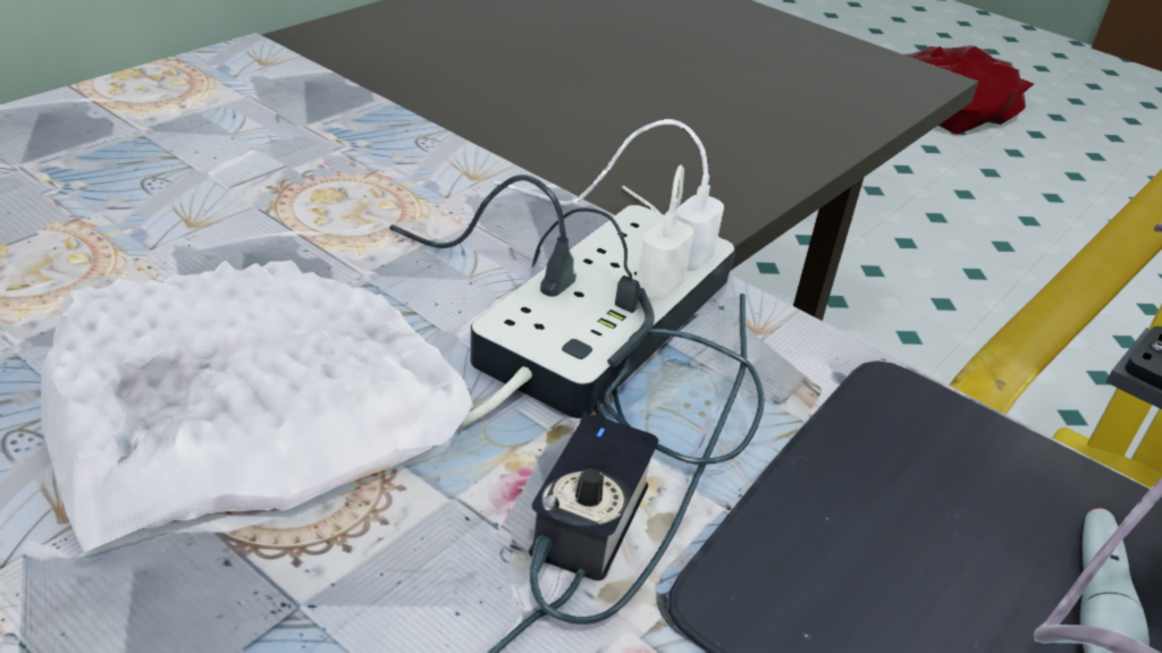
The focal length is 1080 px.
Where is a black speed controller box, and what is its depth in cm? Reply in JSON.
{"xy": [586, 475], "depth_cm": 59.5}
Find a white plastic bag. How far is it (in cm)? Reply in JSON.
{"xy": [123, 371], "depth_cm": 60.8}
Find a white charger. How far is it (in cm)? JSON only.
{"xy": [655, 256], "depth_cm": 75.6}
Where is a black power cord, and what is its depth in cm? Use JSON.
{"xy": [758, 413], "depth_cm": 69.9}
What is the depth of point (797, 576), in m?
0.619
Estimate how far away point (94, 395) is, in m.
0.596
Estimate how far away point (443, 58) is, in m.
1.162
